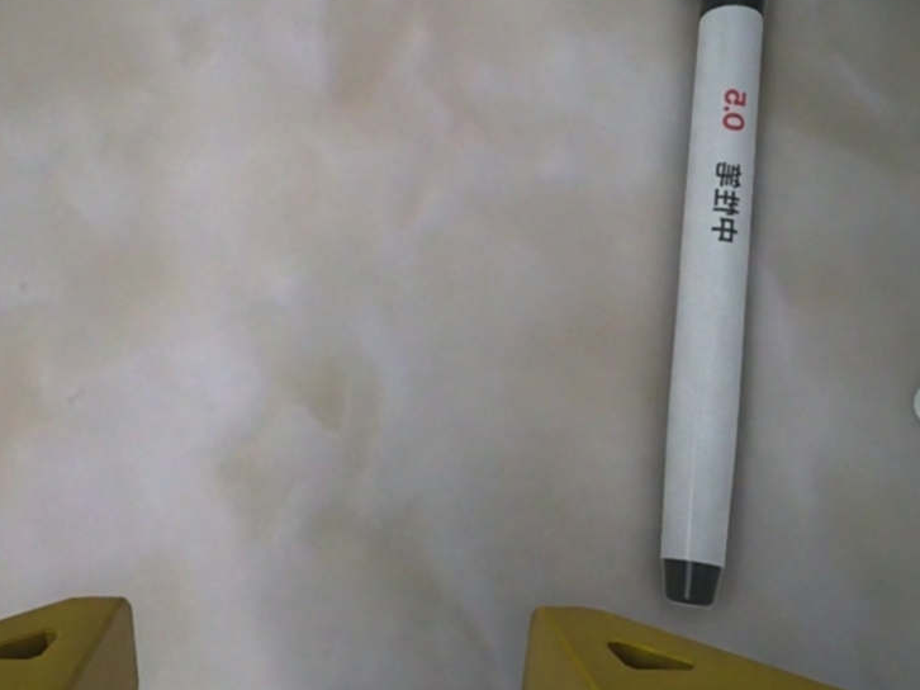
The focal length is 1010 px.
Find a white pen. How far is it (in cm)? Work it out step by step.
Pixel: (703, 376)
Edge pixels: (689, 606), (732, 6)
Size in pixels = sqrt((732 - 689)**2 + (606 - 6)**2) = 602 px
Real size ~ 9.7 cm
Depth = focal length * real size / size in pixels = 1010 * 9.7 / 602 = 16.3 cm
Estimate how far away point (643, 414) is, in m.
0.160
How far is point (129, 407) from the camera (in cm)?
16.2
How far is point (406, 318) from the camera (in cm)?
16.5
